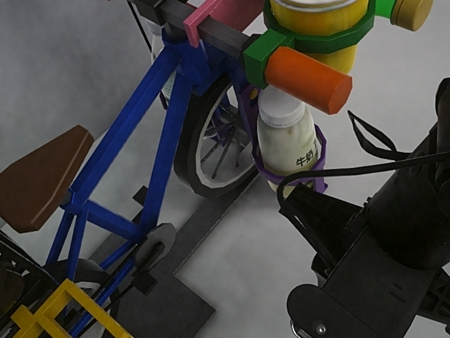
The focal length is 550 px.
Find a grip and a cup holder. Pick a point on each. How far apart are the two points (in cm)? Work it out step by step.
Grip: at (333, 83), depth ≈ 31.6 cm
Cup holder: at (259, 59), depth ≈ 33.3 cm
Offset across the image ≈ 4.5 cm
Depth offset = 33.3 - 31.6 = 1.7 cm
Distance = √(offset across the image² + depth offset²) = √(4.5² + 1.7²) = 4.8 cm
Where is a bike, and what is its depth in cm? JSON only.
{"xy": [173, 313], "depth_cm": 58.5}
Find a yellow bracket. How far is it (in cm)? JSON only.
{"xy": [38, 321], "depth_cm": 39.7}
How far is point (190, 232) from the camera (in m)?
0.63
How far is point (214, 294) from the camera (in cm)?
59.5
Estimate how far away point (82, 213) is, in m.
0.44
